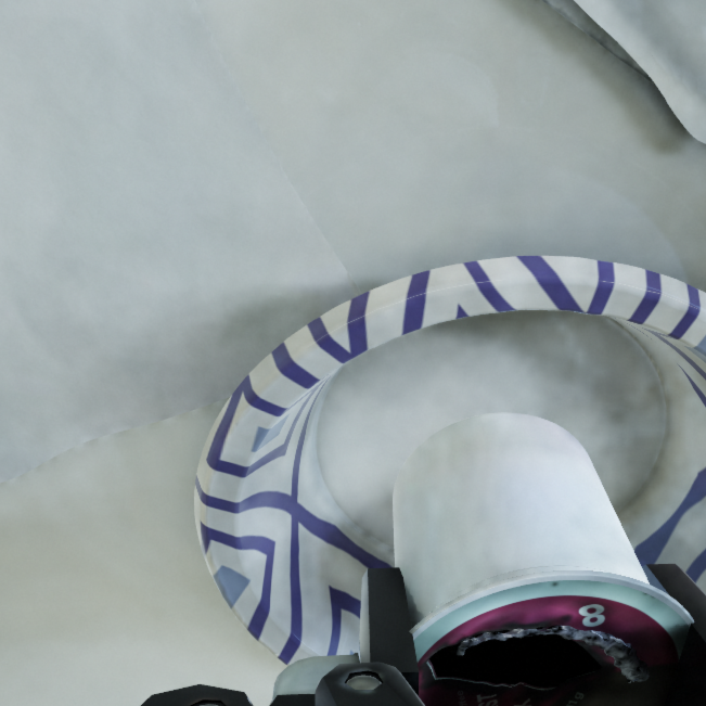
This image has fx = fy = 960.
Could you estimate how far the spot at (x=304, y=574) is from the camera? 262 millimeters.
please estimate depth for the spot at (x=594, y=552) 139 millimeters.
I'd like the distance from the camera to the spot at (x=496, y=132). 215 millimeters.
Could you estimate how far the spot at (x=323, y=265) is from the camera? 233 millimeters.
